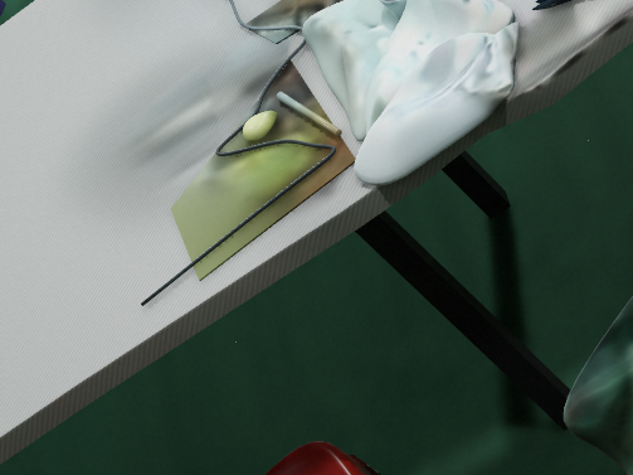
[request] What depth does the camera see the cardboard sheet near (233,198) at?
A. 3.84 metres
B. 2.38 metres
C. 0.92 metres
D. 1.48 metres
[reply] A.
[request] Which is further off, the surface at (107,326) or the surface at (419,306)?
A. the surface at (419,306)
B. the surface at (107,326)
[reply] A.
[request] Does the surface at (0,208) lie beyond 5 metres of the camera?
A. Yes
B. No
[reply] B.
[request] What's the range from the camera to the surface at (157,5)?
A. 2.11 metres
B. 4.23 metres
C. 8.47 metres
[reply] B.
[request] Checking: how far is the surface at (235,90) from my camera right now?
A. 2.83 metres
B. 7.88 metres
C. 3.98 metres
D. 5.60 metres
[reply] C.
[request] Guess how far the surface at (451,313) is from the lens.
A. 2.04 metres
B. 4.08 metres
[reply] B.
[request] Range to the surface at (363,189)?
A. 3.69 metres
B. 7.52 metres
C. 5.27 metres
[reply] A.
